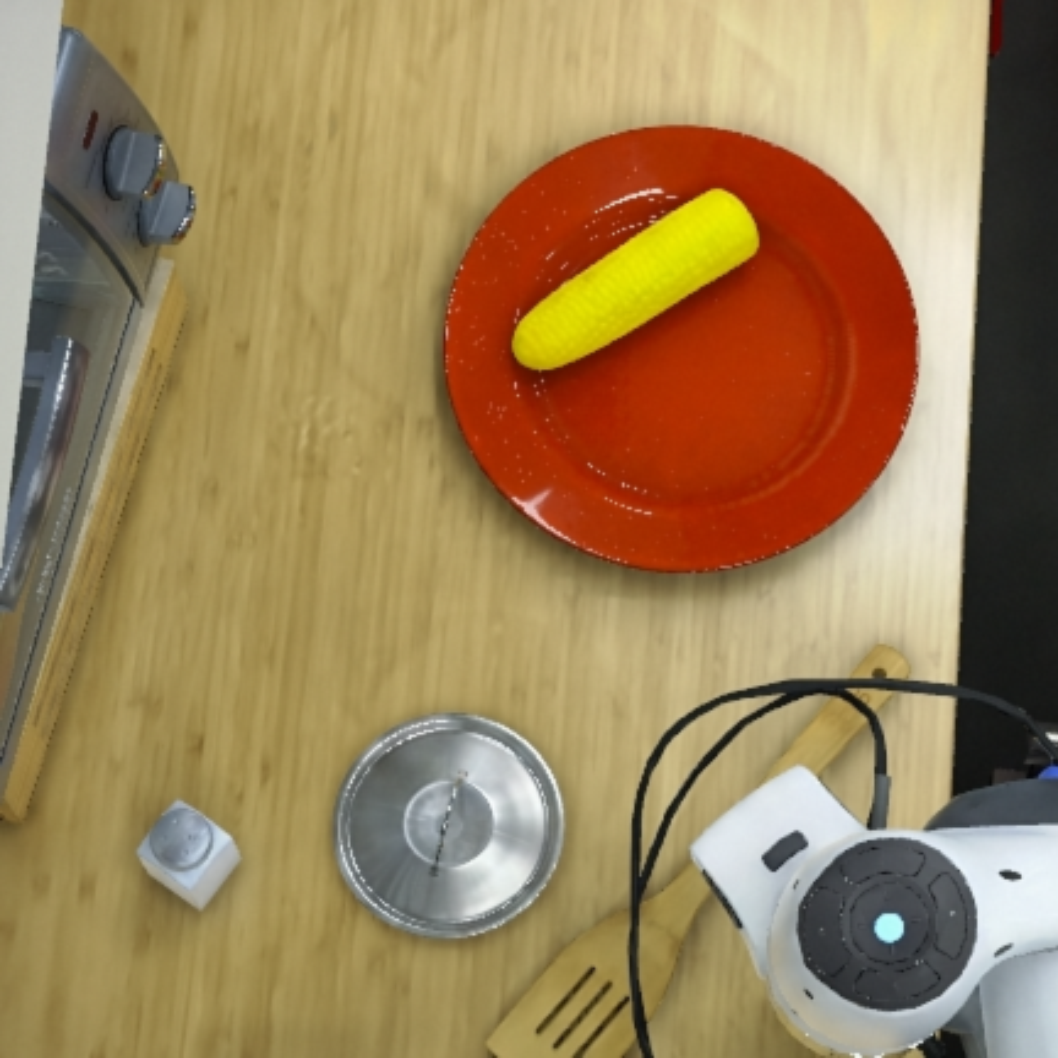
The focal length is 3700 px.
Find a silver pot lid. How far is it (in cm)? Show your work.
Position in the image: (491, 824)
Edge pixels: (333, 825), (565, 825)
Size in the image = 565 − 333 = 232 px
Actual size ≈ 12.2 cm
Depth = focal length × actual size ÷ size in the image = 3700 × 12.2 ÷ 232 = 194.6 cm
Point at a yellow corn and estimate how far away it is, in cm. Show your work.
Position in the image: (718, 231)
Edge pixels: (515, 357), (746, 213)
Size in the image = √((746 − 515)² + (357 − 213)²) = 272 px
Actual size ≈ 14.8 cm
Depth = focal length × actual size ÷ size in the image = 3700 × 14.8 ÷ 272 = 201.3 cm
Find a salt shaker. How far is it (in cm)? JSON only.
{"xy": [180, 855], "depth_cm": 186.8}
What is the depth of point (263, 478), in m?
2.000
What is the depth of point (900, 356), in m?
2.024
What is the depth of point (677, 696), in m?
1.982
